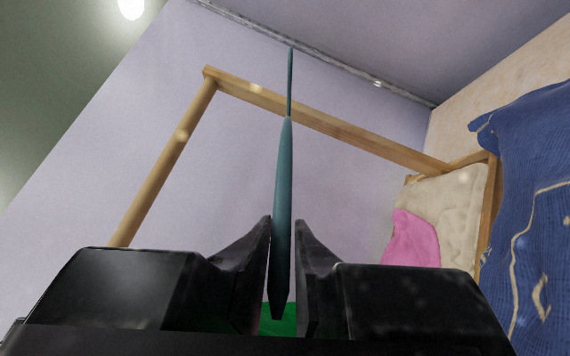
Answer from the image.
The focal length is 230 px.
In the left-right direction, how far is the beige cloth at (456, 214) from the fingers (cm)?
right 27.7
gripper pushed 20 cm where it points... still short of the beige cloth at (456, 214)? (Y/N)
N
